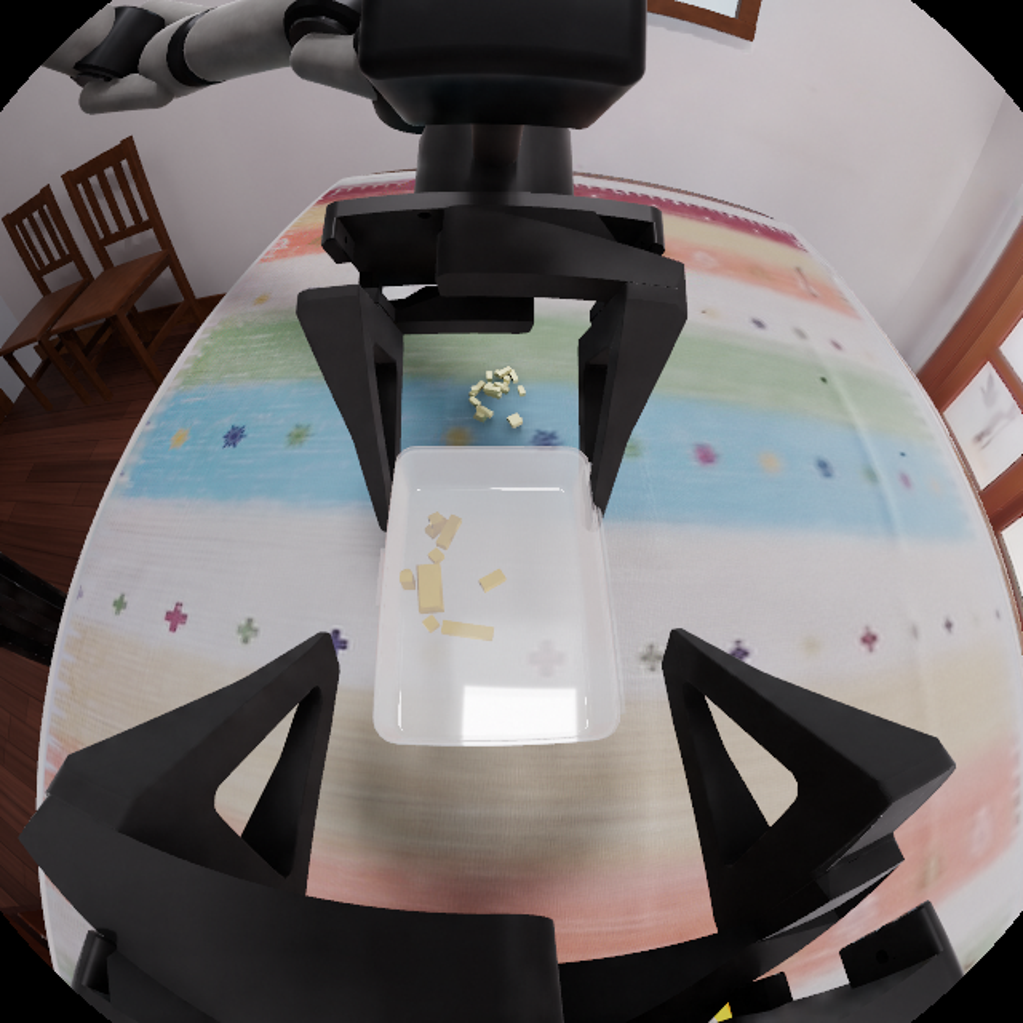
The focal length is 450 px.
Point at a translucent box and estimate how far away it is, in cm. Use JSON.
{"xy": [480, 518], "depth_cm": 13.5}
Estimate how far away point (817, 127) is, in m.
0.817
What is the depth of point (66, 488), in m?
1.113
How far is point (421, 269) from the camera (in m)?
0.149
